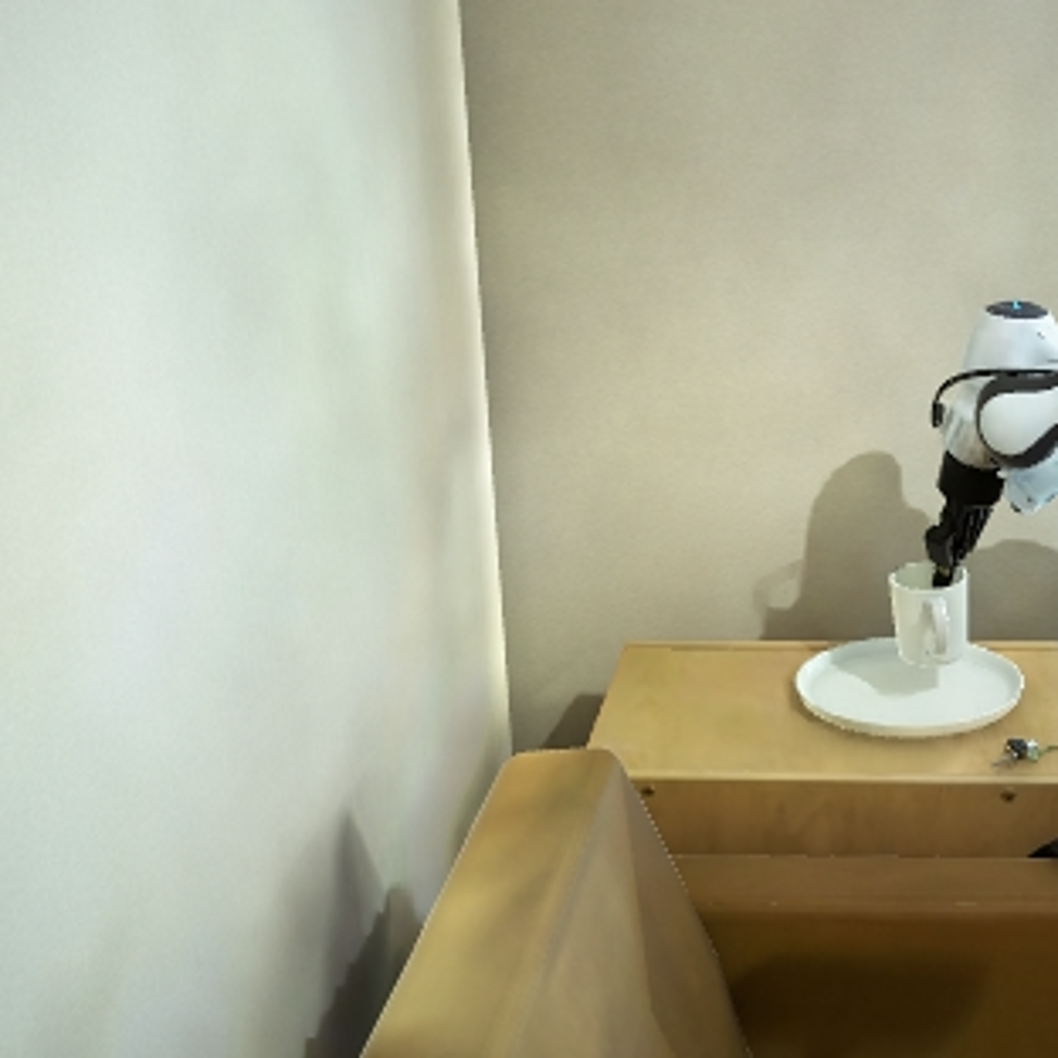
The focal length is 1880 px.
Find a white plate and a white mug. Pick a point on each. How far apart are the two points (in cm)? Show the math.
White plate: at (954, 696), depth ≈ 218.1 cm
White mug: at (941, 612), depth ≈ 207.8 cm
Difference across the image ≈ 11.1 cm
Depth difference = 218.1 - 207.8 = 10.3 cm
Distance = √(difference across the image² + depth difference²) = √(11.1² + 10.3²) = 15.1 cm
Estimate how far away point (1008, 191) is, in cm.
229.7
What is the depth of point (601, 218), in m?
2.35
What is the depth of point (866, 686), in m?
2.22
